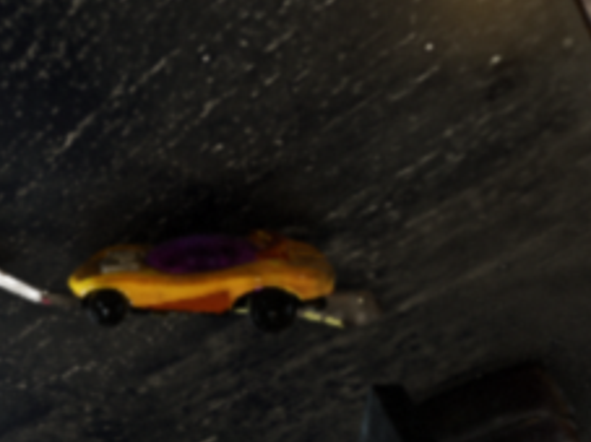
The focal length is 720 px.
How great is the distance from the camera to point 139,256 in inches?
7.87

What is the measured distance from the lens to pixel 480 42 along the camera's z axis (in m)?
0.19

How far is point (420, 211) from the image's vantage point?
222mm

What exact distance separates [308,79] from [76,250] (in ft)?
0.27

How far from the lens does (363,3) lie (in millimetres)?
181

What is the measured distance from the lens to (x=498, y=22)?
190mm

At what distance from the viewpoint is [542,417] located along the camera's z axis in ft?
0.87

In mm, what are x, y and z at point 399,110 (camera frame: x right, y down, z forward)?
(24, -27, 200)

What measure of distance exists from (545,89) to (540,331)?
9.4 centimetres

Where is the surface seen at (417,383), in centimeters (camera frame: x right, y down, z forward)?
(4.3, 6.1, 27.3)

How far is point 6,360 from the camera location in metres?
0.23

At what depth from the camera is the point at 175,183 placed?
0.663ft

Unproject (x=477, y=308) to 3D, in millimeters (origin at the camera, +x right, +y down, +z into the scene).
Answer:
(57, 30, 252)

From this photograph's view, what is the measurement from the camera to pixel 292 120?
197 mm
